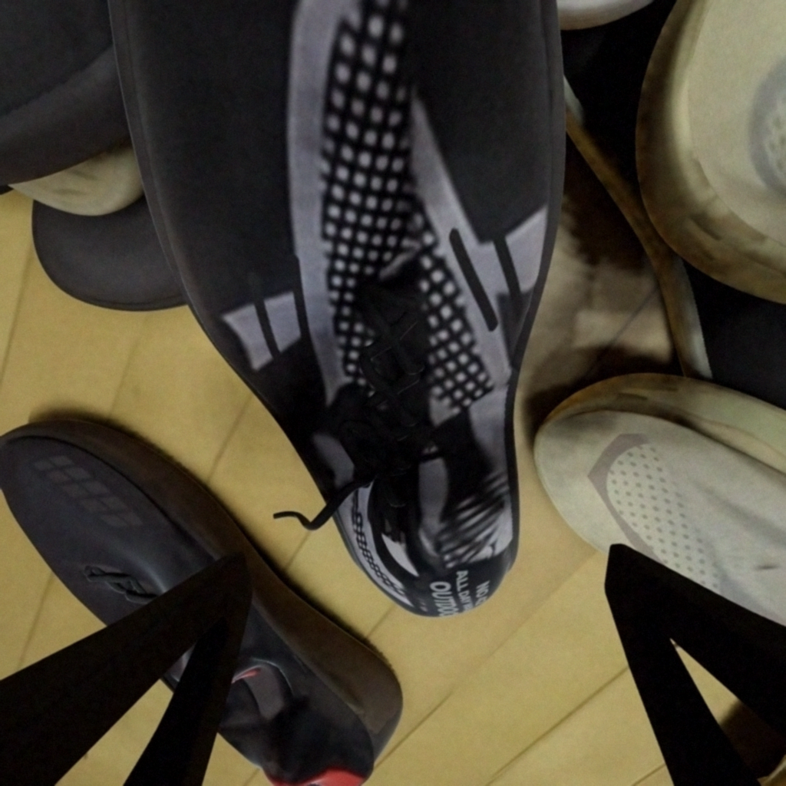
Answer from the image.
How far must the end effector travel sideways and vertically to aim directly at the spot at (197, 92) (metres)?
left by 0.04 meters, then up by 0.10 meters

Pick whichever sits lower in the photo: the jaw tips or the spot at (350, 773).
the spot at (350, 773)

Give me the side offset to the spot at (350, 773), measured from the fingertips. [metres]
left by 0.03 meters

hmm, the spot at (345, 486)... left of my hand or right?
left

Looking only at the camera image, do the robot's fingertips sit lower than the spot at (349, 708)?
no

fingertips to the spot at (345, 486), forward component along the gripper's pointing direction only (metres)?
0.04 meters

